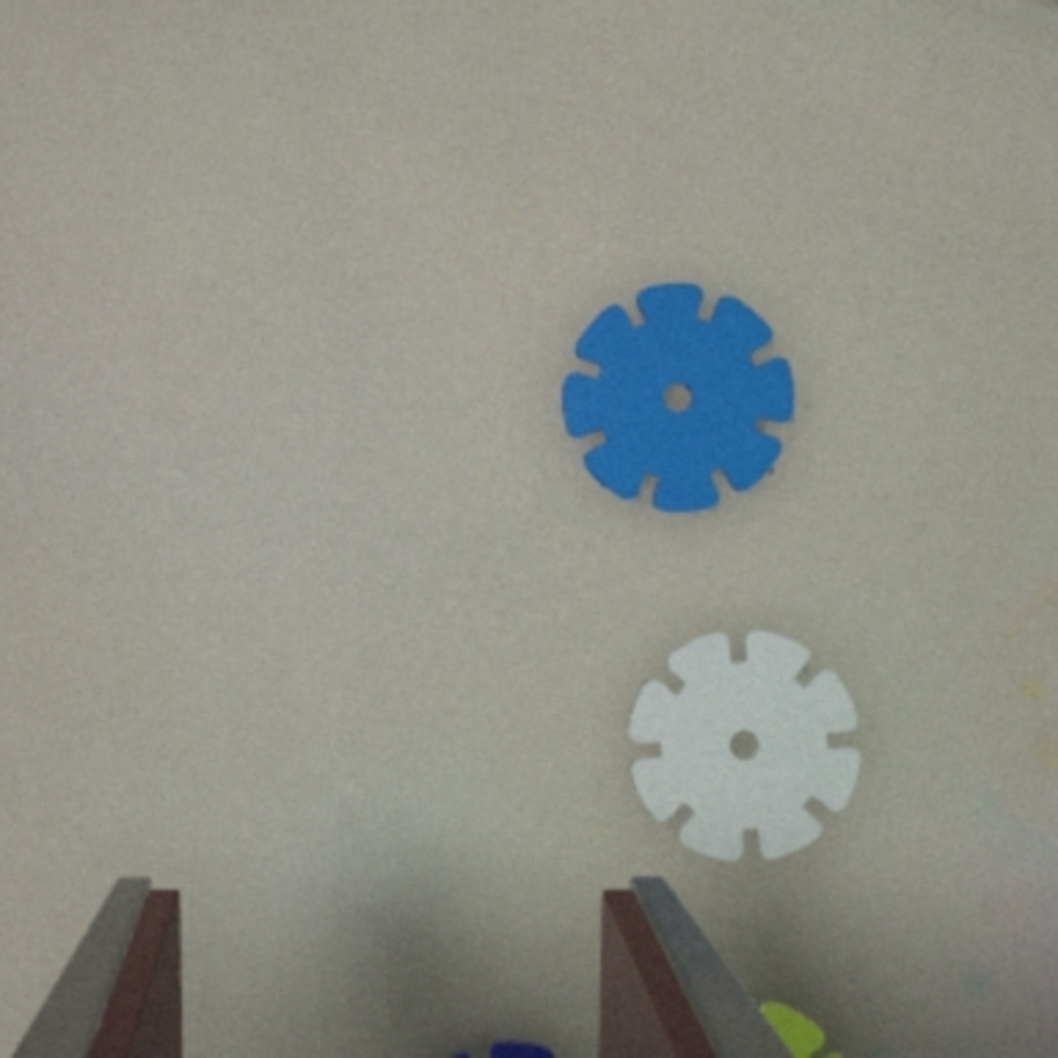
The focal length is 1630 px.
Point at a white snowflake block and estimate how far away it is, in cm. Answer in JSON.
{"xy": [822, 706], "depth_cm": 23.3}
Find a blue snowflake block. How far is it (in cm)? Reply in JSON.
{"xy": [651, 431], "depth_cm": 23.6}
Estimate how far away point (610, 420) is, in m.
0.236
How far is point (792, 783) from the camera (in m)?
0.233
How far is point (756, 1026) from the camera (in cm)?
12.9
